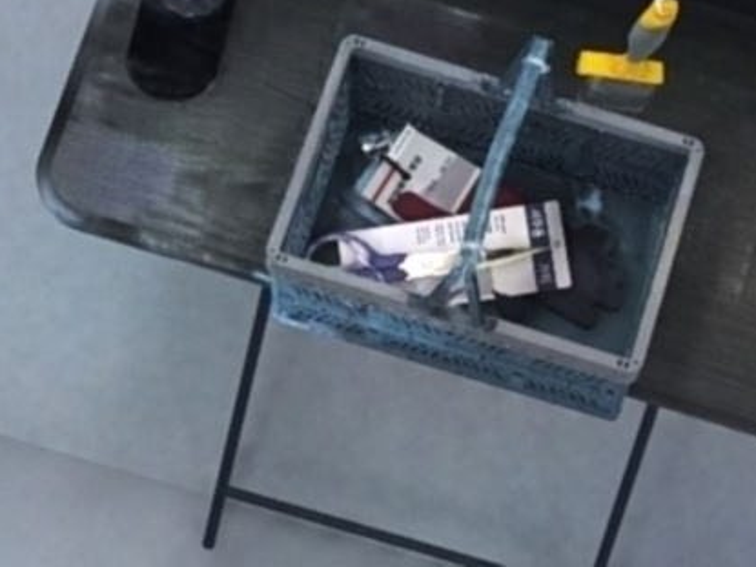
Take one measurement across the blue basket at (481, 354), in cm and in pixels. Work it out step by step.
Physical size ≈ 29.9 cm
Edge pixels: (302, 147), (673, 258)
Size in pixels = √((673 - 302)² + (258 - 147)²) = 387 px
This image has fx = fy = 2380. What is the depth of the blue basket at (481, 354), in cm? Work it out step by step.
Distance from the camera = focal length × physical size / size in pixels = 2380 × 29.9 / 387 = 183.9 cm
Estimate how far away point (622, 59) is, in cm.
180.6
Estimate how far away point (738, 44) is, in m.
2.074
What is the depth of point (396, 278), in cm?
193.6
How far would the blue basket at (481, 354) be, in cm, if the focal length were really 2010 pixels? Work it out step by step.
Distance from the camera = focal length × physical size / size in pixels = 2010 × 29.9 / 387 = 155.3 cm
